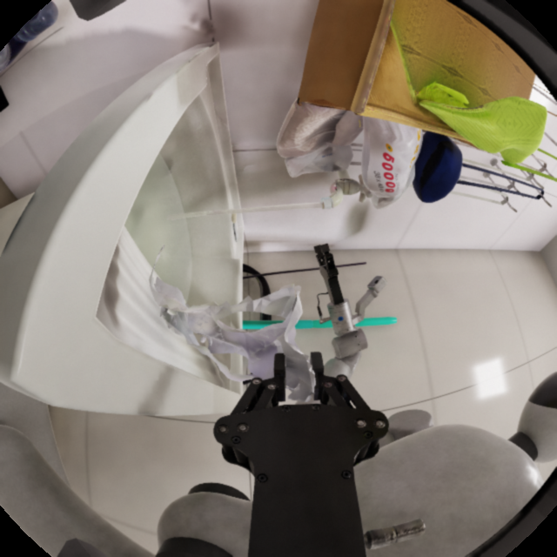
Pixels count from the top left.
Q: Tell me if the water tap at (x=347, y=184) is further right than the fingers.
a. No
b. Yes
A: b
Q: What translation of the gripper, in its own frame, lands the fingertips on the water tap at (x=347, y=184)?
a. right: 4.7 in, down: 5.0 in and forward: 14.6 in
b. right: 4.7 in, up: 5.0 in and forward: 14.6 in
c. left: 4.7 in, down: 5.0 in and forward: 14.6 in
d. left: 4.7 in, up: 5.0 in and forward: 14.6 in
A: b
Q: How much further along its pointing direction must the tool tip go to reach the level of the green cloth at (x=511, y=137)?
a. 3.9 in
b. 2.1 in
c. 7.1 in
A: b
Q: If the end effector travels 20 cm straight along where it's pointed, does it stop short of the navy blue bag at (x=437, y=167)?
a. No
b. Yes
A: b
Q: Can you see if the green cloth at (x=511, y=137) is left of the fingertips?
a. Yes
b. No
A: b
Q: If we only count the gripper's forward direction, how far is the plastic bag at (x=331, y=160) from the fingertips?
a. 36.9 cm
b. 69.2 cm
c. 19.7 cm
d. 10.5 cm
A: a
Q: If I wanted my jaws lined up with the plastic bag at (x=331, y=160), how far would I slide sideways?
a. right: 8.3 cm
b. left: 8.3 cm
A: a
